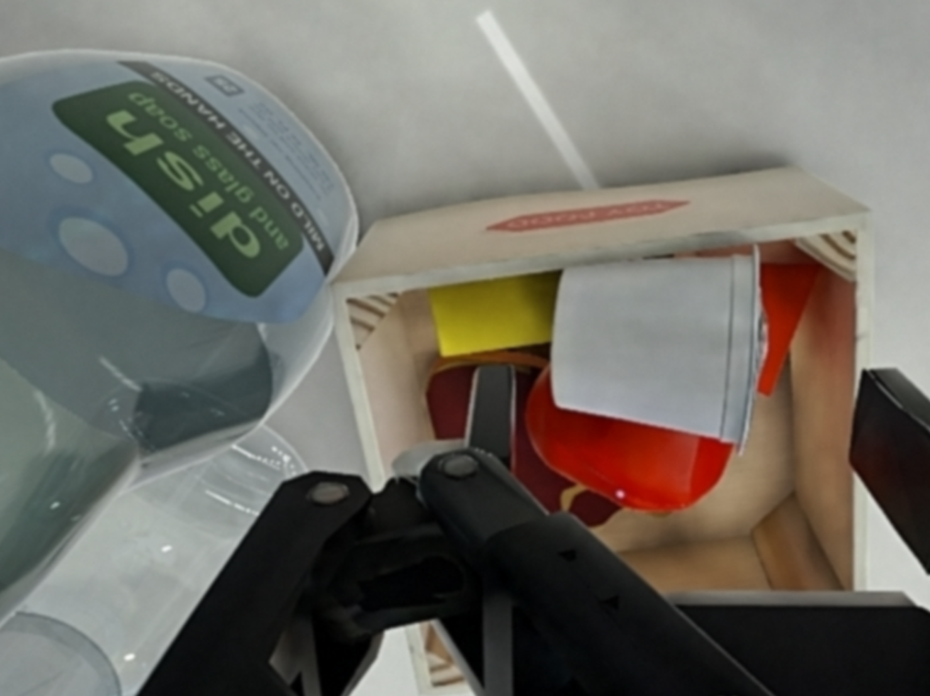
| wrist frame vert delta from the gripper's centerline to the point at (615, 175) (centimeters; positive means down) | -3 |
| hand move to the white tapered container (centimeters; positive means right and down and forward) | 0, -1, 1 |
